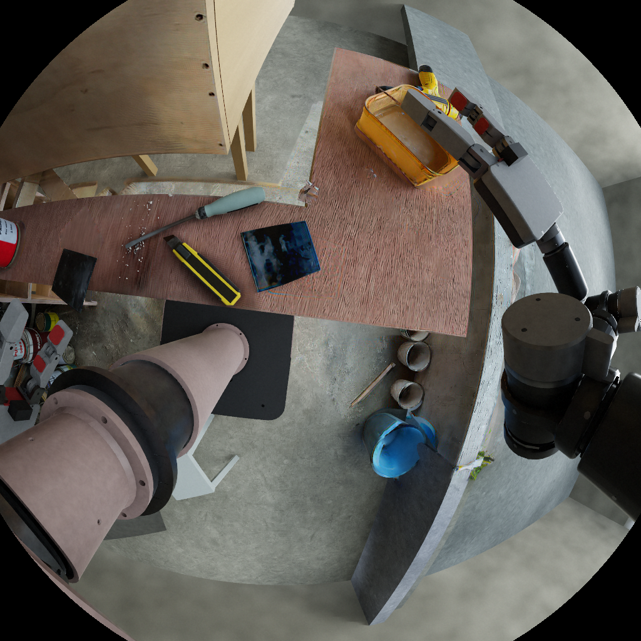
> what is distance of the thin square sheet at (266, 248) to the camera
Answer in a sentence.
Judging by eye, the thin square sheet at (266, 248) is 14.3 in from the camera.
> 110 in: is the grey-brown pot at (404, 391) farther than that from the camera? Write 1 for yes and 0 for no.
0
> Which one is closer up, the blue bucket at (390, 434) or the spot at (289, 245)? Answer in a sentence.
Of the spot at (289, 245) and the blue bucket at (390, 434), the one nearer the lens is the spot at (289, 245).
> How far does the camera sit from the thin dark rectangular plate at (79, 265)? Answer in a sentence.
From the viewpoint of this photo, the thin dark rectangular plate at (79, 265) is 11.8 in away.
> If I'm looking through this camera, how far away is the spot at (417, 365)? Answer in a sentence.
Seen from the camera, the spot at (417, 365) lies at a depth of 46.9 in.
> is the spot at (281, 276) further away than 20 in from cam
Write 1 for yes and 0 for no.
0
